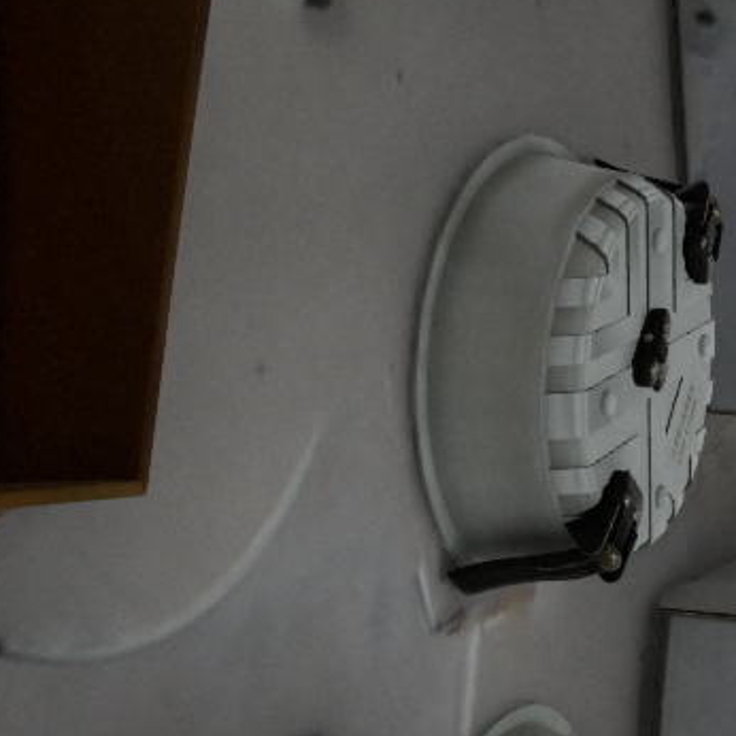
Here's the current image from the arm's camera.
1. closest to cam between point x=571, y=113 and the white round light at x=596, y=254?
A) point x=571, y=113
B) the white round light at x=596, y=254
B
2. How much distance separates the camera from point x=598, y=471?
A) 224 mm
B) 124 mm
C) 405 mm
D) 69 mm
C
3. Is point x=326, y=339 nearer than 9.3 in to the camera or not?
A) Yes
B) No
B
